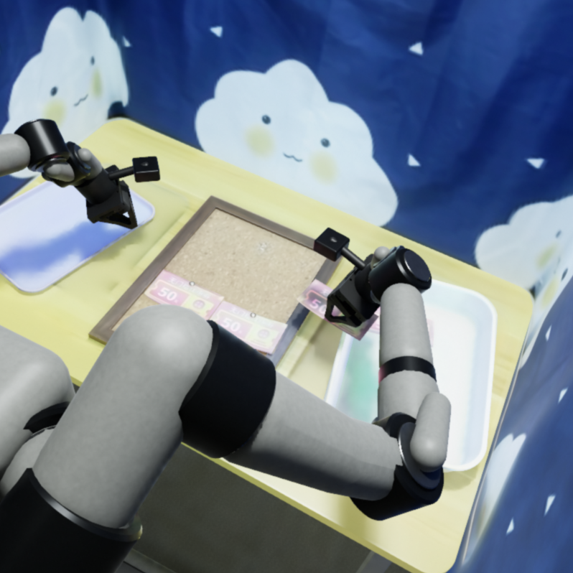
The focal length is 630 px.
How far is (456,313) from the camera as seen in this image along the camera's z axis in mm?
1168

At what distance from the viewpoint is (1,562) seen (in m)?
0.404

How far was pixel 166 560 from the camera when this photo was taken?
1534mm

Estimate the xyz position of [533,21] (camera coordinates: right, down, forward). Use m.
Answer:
(0.364, -0.392, 0.928)

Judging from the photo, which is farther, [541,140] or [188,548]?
[188,548]

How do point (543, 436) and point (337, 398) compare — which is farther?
point (337, 398)

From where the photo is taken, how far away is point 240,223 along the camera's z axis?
1.255 metres

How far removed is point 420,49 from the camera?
1.064 m

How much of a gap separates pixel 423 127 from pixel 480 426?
54.2 centimetres

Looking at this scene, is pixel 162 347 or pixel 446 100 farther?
pixel 446 100

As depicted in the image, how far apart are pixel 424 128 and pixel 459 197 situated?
0.150 metres

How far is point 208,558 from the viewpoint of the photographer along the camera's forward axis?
1.547m

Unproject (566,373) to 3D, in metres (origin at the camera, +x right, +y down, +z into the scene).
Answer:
(0.354, 0.110, 0.786)

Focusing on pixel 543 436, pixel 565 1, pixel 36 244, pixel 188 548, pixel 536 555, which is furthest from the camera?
pixel 188 548

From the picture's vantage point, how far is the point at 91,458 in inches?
16.21

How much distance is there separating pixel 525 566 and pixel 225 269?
2.364ft

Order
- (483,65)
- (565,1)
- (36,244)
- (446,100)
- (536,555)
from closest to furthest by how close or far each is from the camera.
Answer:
(536,555)
(565,1)
(483,65)
(446,100)
(36,244)

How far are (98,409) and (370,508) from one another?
283mm

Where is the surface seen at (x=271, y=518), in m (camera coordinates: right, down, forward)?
(-0.040, 0.606, 1.629)

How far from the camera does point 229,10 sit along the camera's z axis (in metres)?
1.182

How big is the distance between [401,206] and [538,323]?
35.7cm

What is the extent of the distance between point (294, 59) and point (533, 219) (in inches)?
21.10

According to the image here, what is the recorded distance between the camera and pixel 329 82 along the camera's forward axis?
3.856 ft
